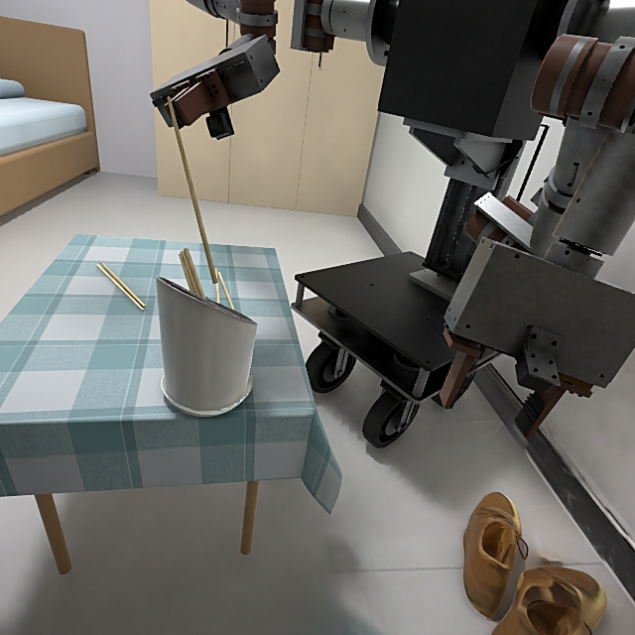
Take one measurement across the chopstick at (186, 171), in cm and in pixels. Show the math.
Real size: about 20.4 cm
Edges: (168, 97), (215, 283)
Apparent size = sqrt((215 - 168)^2 + (283 - 97)^2) = 192 px
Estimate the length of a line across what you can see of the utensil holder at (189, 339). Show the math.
Real size: about 11.0 cm
Edges: (160, 340), (251, 355)
Apparent size = sqrt((251 - 160)^2 + (355 - 340)^2) = 92 px
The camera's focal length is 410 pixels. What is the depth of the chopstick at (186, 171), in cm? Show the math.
Distance = focal length * real size / apparent size = 410 * 20.4 / 192 = 43.6 cm
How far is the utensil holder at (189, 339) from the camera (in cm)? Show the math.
Distance = focal length * real size / apparent size = 410 * 11.0 / 92 = 49.0 cm
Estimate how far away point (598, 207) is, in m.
0.31
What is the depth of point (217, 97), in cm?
48.5
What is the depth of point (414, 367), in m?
0.97
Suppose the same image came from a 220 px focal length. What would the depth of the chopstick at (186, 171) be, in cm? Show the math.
Distance = focal length * real size / apparent size = 220 * 20.4 / 192 = 23.4 cm
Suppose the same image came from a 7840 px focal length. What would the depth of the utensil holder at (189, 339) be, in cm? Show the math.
Distance = focal length * real size / apparent size = 7840 * 11.0 / 92 = 937.4 cm
